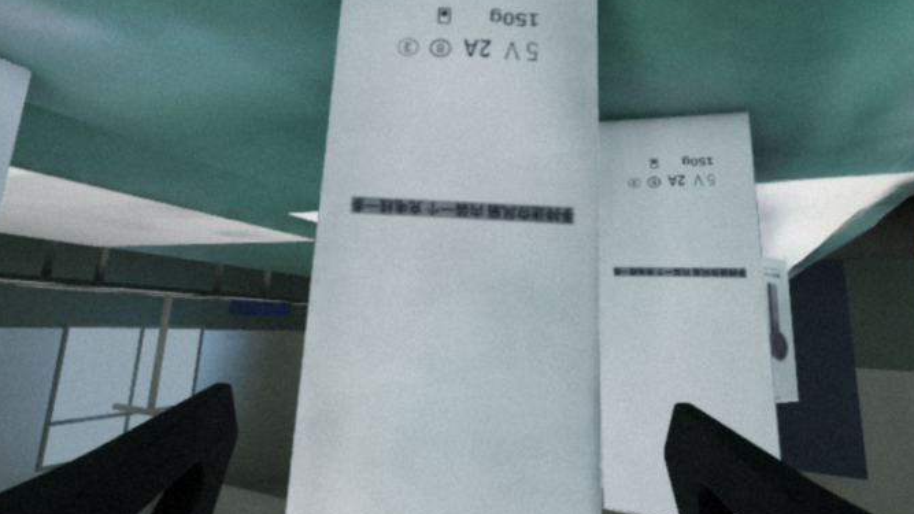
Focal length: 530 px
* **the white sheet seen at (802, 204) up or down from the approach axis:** down
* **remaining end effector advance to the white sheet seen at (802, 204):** 31 centimeters
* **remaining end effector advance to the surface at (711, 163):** 15 centimeters
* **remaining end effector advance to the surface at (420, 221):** 3 centimeters
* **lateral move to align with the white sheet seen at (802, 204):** right: 27 centimeters
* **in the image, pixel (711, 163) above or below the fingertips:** above
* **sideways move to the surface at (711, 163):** right: 12 centimeters
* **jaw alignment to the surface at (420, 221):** left: 1 centimeter, up: 3 centimeters
